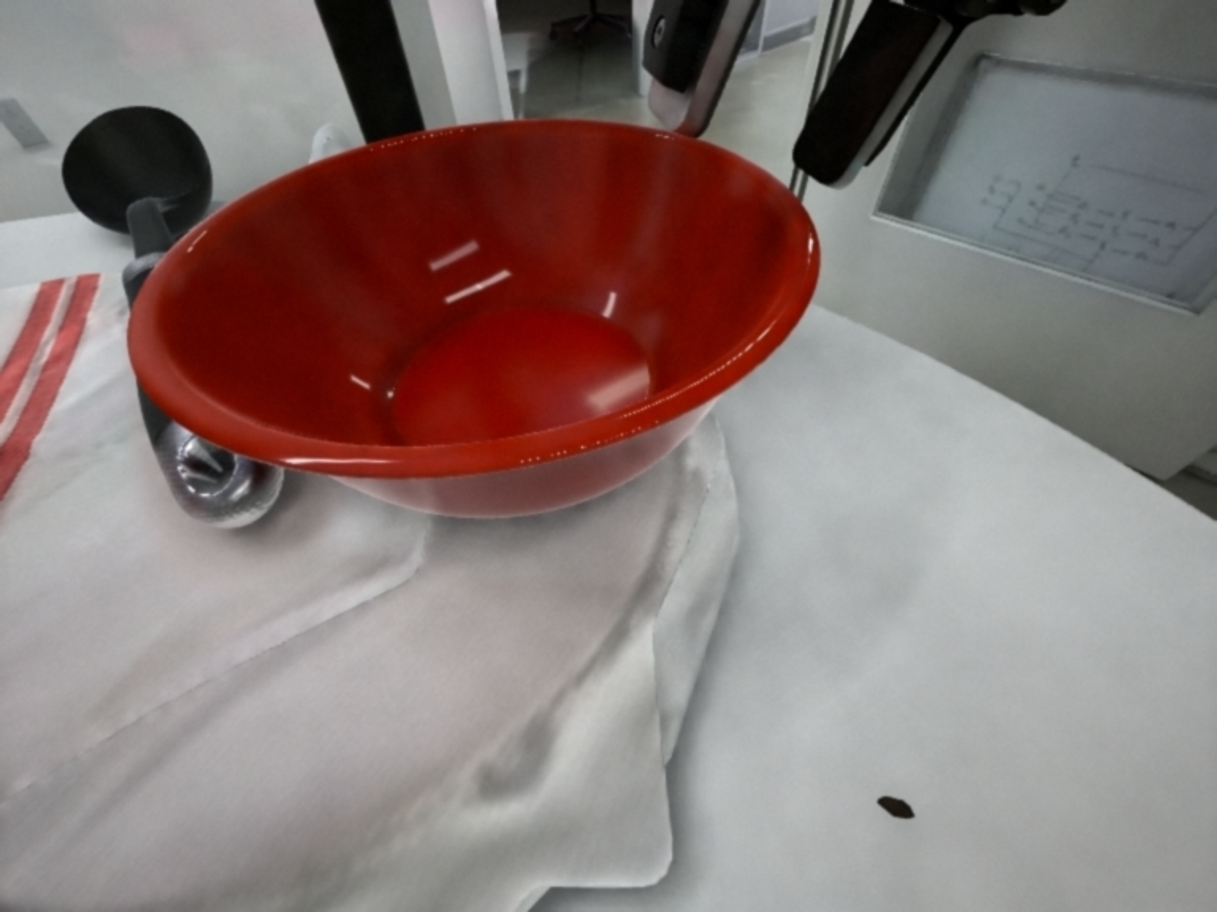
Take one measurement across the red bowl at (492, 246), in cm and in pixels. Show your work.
Physical size ≈ 14.0 cm
Opposite edges: (129, 318), (801, 318)
Apparent size = 801 - 129 = 672 px
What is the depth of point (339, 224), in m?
0.17
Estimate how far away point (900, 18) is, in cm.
11.2
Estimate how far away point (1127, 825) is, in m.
0.10
